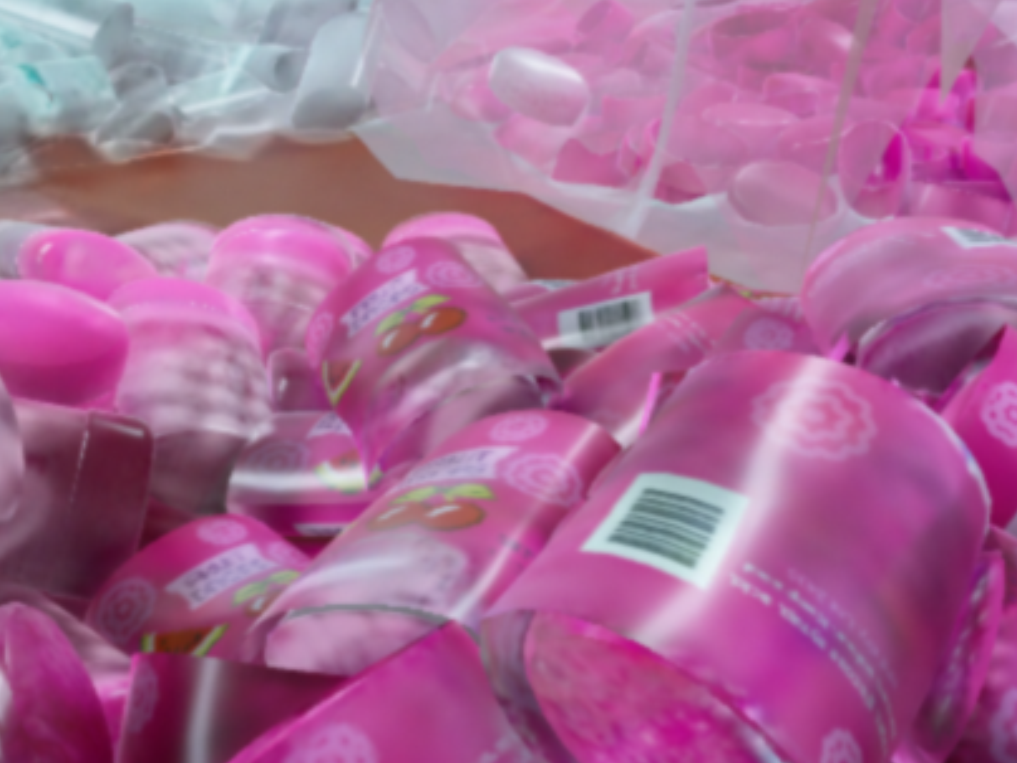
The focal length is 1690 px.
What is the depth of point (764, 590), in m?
0.176
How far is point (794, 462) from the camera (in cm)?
19.8
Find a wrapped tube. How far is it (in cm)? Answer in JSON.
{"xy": [811, 663], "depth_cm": 17.1}
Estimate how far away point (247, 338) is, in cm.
39.5
